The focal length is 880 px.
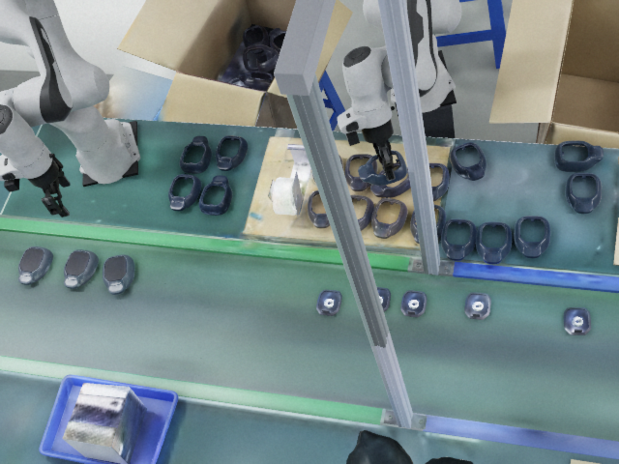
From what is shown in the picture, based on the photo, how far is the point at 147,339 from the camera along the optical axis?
231.3 cm

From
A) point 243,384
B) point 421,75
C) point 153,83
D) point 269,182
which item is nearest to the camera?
point 421,75

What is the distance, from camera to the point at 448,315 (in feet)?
7.148

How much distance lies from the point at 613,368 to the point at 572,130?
68.3 centimetres

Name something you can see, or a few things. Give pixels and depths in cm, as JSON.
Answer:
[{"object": "grey metal post", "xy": [411, 122], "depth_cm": 170.6}, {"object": "dark navy ring housing", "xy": [365, 218], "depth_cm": 232.8}]

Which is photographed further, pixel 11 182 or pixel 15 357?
pixel 15 357

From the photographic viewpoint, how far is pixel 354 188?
2.393 m

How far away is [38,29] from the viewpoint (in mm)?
2035

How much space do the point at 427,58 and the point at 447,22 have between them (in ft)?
0.829

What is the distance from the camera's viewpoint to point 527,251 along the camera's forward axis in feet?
7.186

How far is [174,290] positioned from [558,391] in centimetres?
102.3

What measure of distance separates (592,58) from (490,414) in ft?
4.453

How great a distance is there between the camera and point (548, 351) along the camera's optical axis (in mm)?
2079

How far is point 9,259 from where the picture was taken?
8.349ft

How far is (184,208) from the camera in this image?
8.148 ft

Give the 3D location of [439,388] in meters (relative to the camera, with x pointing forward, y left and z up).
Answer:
(2.085, -0.308, -0.370)

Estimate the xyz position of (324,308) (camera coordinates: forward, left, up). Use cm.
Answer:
(225.3, -3.8, -19.7)
